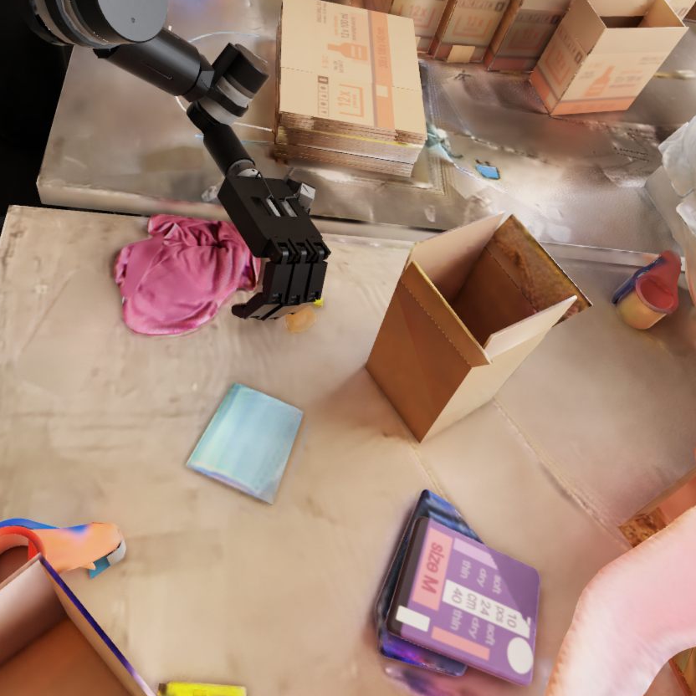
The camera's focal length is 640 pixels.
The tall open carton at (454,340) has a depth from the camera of 77.4 cm.
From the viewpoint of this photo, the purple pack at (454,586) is 84.7 cm away.
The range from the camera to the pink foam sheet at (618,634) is 65.4 cm.
